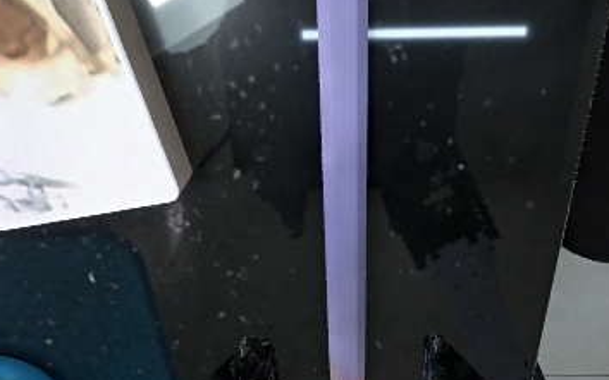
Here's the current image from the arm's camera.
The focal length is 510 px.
**Question:** distance from camera to the purple stick at <351, 7>? Round it. Don't use digits.
**Answer:** nine centimetres

**Question:** Is the spot at pixel <148, 88> nearer to the camera than the spot at pixel <604, 183>, or the other way round?
**Answer:** the spot at pixel <148, 88>

**Question:** How long would a straight line from the purple stick at <351, 7> to the spot at pixel <198, 270> be? Round it. Don't use digits.
**Answer:** seven centimetres

**Question:** Measure the straight-line distance from the spot at pixel <196, 337> to the spot at pixel <148, 88>. Round it. Don't use digits.
**Answer:** seven centimetres

